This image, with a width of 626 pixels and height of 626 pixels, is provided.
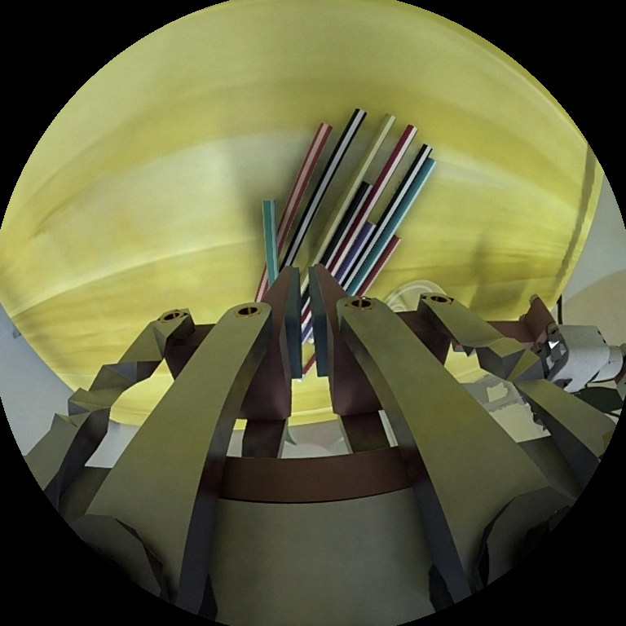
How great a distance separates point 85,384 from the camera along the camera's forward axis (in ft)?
0.716

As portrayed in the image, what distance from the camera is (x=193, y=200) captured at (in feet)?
0.362

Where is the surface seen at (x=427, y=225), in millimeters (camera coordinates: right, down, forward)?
(86, -66, 143)

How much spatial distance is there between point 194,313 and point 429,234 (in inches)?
7.82

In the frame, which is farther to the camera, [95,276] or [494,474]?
[95,276]

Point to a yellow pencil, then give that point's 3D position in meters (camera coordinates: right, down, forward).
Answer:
(374, 147), at (0.035, -0.094, 0.098)

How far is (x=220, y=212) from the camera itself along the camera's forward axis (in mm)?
119

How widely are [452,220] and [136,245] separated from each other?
0.238m

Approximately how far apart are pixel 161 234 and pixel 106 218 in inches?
1.98

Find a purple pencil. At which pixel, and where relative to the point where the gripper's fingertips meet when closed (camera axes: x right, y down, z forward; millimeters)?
(342, 275), offset (25, -14, 46)

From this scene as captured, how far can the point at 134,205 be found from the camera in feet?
0.330

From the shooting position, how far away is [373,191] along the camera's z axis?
118 millimetres

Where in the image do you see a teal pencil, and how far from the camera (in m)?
(272, 250), 0.128 m

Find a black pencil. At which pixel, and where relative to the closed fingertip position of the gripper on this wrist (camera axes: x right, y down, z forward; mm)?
[321,193], offset (9, -55, 6)

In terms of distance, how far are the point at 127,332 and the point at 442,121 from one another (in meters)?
0.315

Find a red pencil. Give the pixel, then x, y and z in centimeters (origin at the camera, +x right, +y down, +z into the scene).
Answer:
[316, 148], at (0.2, -8.8, 9.7)

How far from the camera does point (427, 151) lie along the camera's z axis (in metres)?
0.100

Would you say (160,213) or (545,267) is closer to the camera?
(160,213)

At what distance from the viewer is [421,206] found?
13.3 centimetres

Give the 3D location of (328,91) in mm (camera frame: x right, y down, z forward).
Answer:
(8, -121, 79)

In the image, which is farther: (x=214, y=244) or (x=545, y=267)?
(x=545, y=267)

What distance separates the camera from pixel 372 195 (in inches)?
4.69
